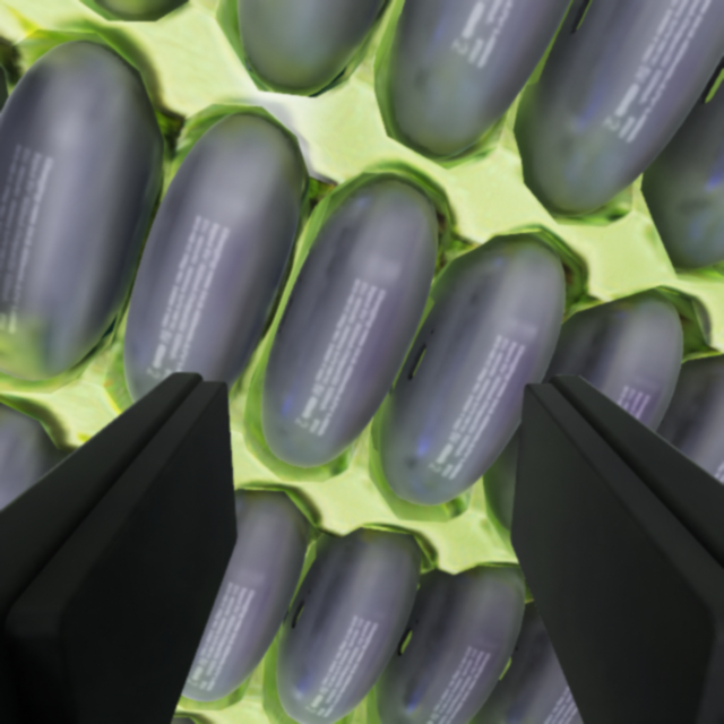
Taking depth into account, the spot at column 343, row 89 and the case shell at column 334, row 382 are 5.5 centimeters apart.
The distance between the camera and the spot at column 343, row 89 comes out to 10.9 centimeters.
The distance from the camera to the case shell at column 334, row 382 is 11.6 centimeters.
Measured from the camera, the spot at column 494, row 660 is 14.7 centimeters away.
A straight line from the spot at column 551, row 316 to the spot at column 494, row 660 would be 8.9 centimeters long.
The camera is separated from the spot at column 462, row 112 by 10.5 centimeters.
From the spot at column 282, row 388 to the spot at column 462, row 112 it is 6.3 centimeters.
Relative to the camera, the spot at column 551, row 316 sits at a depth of 11.9 centimeters.
